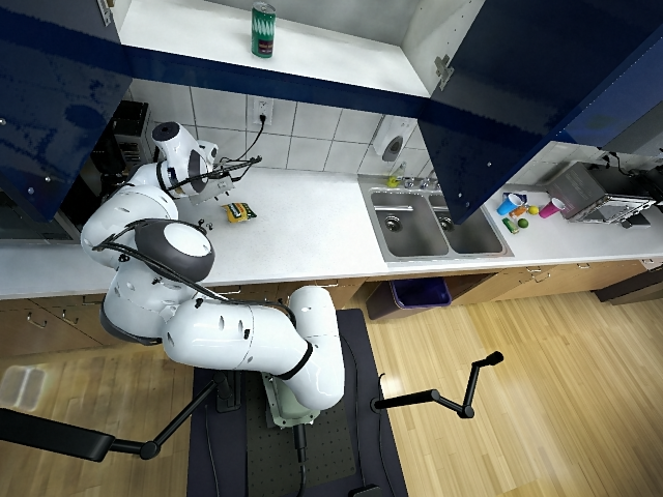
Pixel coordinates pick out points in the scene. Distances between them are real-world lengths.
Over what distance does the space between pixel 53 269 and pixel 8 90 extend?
80.8 centimetres

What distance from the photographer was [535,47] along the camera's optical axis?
0.53m

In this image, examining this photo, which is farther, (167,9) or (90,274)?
(90,274)

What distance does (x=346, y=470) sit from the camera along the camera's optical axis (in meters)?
0.81

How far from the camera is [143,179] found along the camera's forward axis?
0.68 metres

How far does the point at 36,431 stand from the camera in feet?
1.26

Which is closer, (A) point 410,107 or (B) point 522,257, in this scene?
(A) point 410,107

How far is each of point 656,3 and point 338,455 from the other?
1.11m

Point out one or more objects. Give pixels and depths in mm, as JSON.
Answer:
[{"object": "cupboard door", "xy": [652, 135], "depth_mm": 1216}, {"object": "cabinet door", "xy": [20, 337], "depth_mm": 1208}, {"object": "green soda can", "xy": [264, 41], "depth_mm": 704}]

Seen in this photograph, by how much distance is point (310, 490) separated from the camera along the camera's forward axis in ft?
2.54

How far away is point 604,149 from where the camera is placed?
1239mm

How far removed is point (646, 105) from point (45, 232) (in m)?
2.16

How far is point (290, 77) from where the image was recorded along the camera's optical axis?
745 millimetres

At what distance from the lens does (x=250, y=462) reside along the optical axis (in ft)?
2.51

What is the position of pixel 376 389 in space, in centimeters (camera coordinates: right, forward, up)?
(15.5, 96.5, -48.8)

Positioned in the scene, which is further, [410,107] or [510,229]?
[510,229]

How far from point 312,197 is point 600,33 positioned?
1106 mm

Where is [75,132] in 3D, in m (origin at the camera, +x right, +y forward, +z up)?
(-0.450, 0.491, 0.205)
